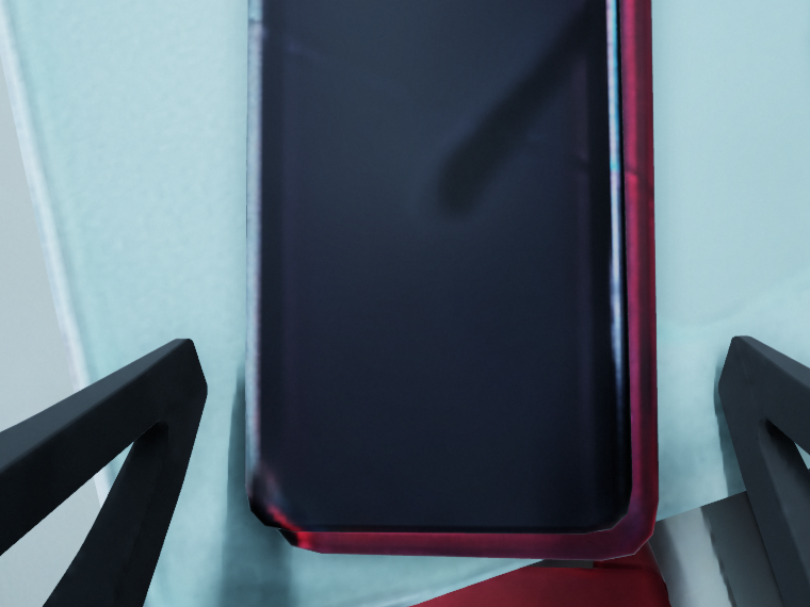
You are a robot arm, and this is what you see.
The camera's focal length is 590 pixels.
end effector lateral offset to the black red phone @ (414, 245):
left 0.010 m
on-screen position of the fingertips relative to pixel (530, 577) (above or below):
above
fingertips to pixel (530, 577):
0.361 m
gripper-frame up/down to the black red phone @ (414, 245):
up 0.015 m
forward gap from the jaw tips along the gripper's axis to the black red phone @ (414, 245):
0.017 m
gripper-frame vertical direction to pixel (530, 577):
down
